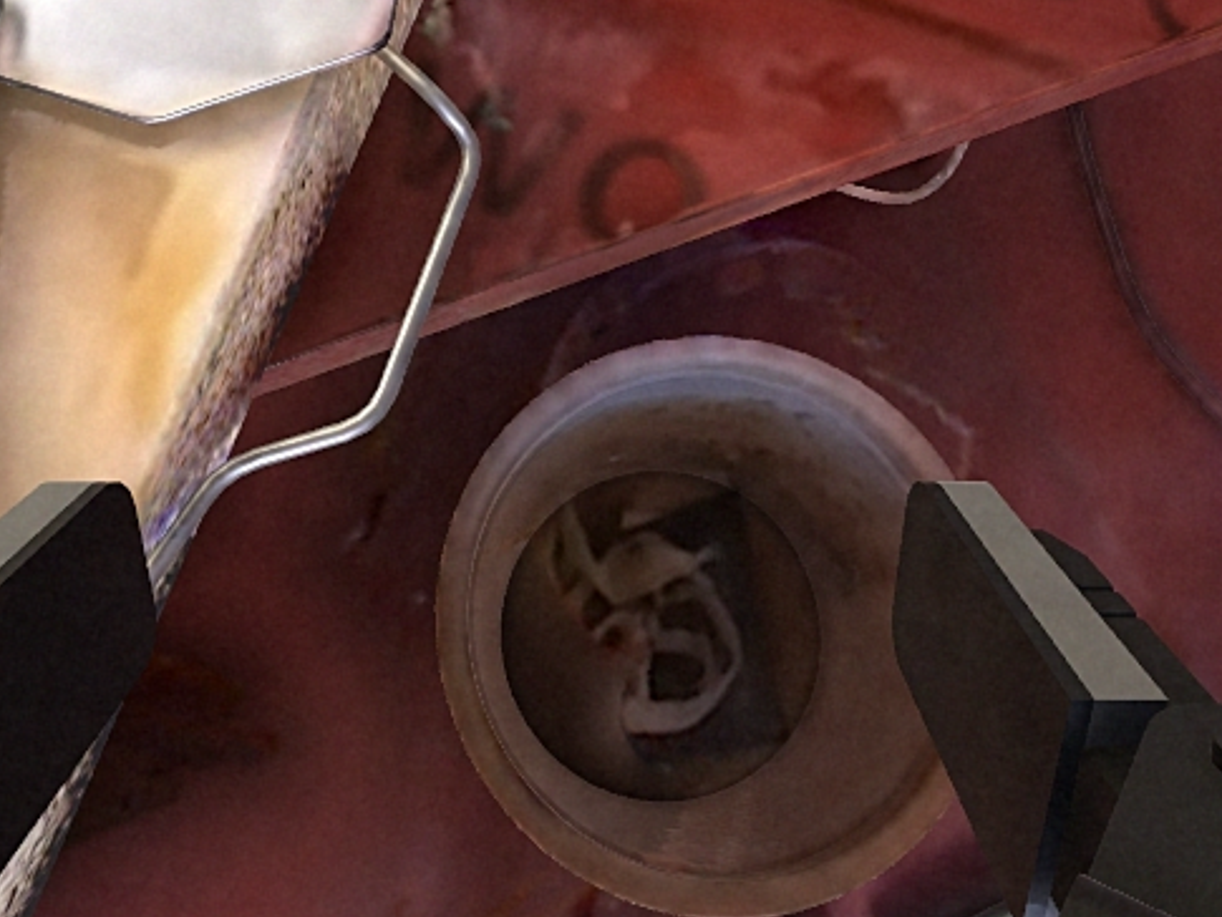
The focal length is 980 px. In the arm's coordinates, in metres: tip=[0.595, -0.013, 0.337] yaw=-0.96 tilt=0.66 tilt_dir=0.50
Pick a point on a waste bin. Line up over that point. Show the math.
Waste bin: pixel (716, 555)
Where the gripper would land: (518, 652)
Gap right in the picture ~ 0.105 m
Gap up in the picture ~ 0.051 m
Picture right, in the arm's axes = (cos(yaw), sin(yaw)) = (cos(-0.96), sin(-0.96)) = (0.574, -0.819)
Picture up, in the arm's axes = (-sin(yaw), cos(yaw)) = (0.819, 0.574)
Move = gap right * picture right + gap up * picture up = 0.105 * (0.574, -0.819) + 0.051 * (0.819, 0.574) = (0.102, -0.057) m
New position = tip + move = (0.595, -0.013) + (0.102, -0.057) = (0.697, -0.070) m
Distance to move = sqrt(0.102**2 + (-0.057)**2) = 0.117 m
Already lined up (within 0.02 m)? 0.117 >= 0.02, so no
